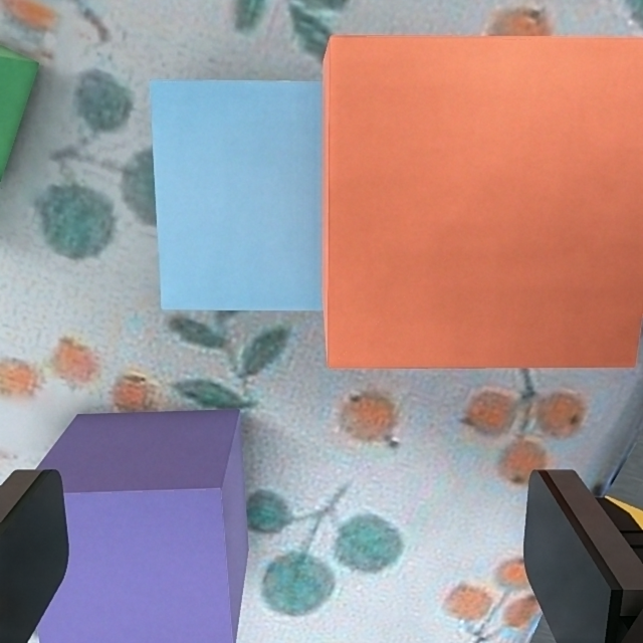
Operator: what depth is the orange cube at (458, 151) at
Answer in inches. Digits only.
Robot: 5.8
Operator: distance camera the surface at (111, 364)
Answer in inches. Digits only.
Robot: 12.1
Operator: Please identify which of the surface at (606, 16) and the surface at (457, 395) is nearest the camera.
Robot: surface at (606, 16)
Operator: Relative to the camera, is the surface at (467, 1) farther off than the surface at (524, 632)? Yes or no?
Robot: no
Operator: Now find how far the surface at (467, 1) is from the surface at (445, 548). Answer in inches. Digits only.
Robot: 9.3
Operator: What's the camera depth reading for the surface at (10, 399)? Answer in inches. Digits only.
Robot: 12.2
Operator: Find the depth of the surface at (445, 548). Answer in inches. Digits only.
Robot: 13.2
